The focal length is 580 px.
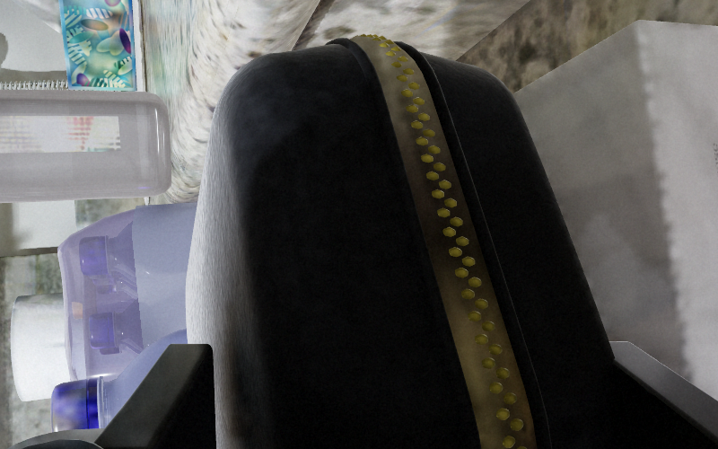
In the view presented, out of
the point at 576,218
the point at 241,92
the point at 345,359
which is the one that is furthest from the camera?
the point at 576,218

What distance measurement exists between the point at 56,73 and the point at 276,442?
106.6 centimetres

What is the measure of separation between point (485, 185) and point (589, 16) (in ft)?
0.415

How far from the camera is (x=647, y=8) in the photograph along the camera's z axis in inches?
6.78

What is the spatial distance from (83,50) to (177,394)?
2.631 ft

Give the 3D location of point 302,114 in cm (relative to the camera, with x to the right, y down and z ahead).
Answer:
(-0.9, -1.7, 9.1)

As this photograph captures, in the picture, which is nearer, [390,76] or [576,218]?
[390,76]

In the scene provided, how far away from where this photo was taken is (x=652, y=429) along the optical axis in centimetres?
7.7

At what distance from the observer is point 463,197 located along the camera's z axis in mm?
92

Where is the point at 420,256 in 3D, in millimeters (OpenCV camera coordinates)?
(9, 5, 83)

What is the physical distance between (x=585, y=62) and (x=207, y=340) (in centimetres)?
10.2

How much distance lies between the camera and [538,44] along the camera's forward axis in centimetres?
21.5

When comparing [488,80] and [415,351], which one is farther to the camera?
[488,80]

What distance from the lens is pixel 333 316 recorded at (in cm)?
7.7

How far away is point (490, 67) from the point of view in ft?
0.797

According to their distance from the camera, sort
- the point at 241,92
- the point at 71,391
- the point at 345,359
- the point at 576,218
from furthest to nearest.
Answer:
the point at 71,391
the point at 576,218
the point at 241,92
the point at 345,359

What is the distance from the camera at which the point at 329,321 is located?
0.251 ft

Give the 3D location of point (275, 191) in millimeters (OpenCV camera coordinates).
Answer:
(-13, -5, 86)

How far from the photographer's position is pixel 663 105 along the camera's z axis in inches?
4.63

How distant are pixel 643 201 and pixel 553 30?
11.0cm

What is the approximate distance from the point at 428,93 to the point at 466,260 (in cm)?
3.2

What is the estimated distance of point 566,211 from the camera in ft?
0.455

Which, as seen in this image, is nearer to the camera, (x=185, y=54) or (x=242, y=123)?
(x=242, y=123)
